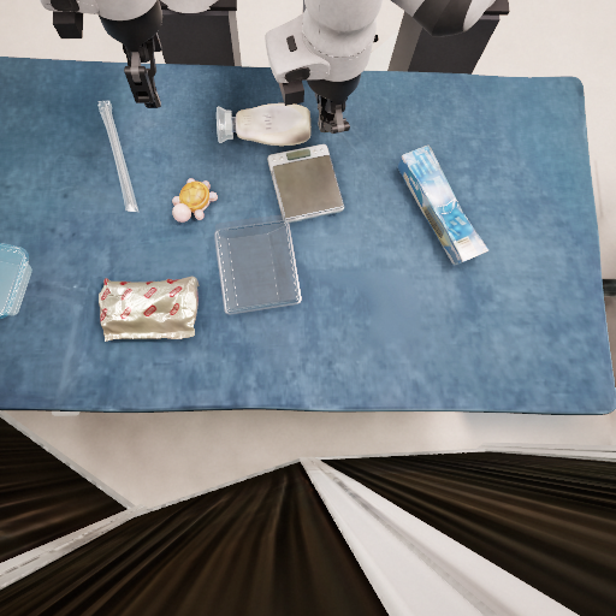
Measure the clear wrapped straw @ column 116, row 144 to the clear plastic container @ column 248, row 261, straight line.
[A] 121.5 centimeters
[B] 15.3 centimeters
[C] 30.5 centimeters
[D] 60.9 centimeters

C

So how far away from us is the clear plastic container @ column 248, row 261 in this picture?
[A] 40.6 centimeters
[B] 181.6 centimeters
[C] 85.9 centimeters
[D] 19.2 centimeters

C

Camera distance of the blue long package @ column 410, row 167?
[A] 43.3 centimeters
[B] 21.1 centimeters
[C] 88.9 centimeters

C

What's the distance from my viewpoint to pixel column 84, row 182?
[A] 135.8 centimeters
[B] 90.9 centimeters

B

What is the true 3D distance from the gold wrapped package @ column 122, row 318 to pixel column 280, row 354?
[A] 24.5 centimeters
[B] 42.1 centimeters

A

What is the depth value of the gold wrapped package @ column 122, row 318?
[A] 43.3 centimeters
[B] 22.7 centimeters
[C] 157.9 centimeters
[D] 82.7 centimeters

D

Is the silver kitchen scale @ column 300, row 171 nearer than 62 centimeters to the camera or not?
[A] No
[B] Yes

A

